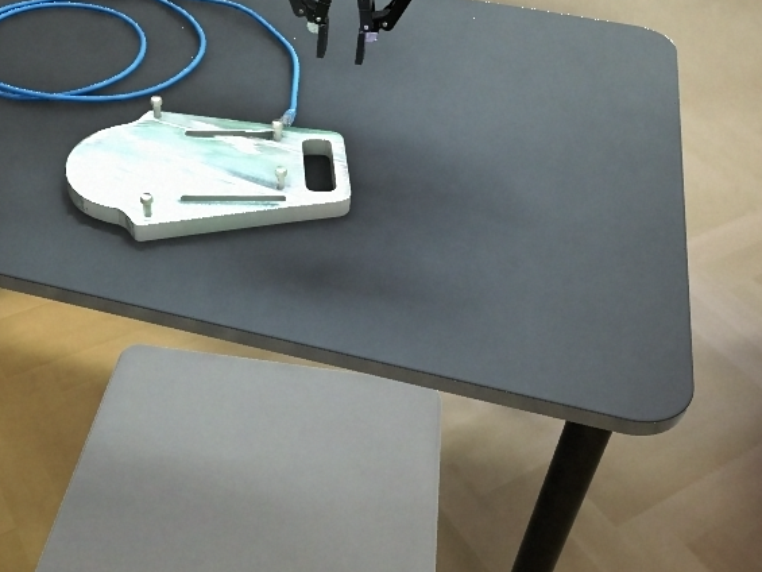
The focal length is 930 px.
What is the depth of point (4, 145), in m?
0.981
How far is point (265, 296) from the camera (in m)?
0.828
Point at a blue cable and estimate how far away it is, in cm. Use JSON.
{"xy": [33, 95], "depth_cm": 103.2}
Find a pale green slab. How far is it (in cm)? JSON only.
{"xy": [176, 154], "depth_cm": 94.2}
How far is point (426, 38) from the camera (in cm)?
119.0
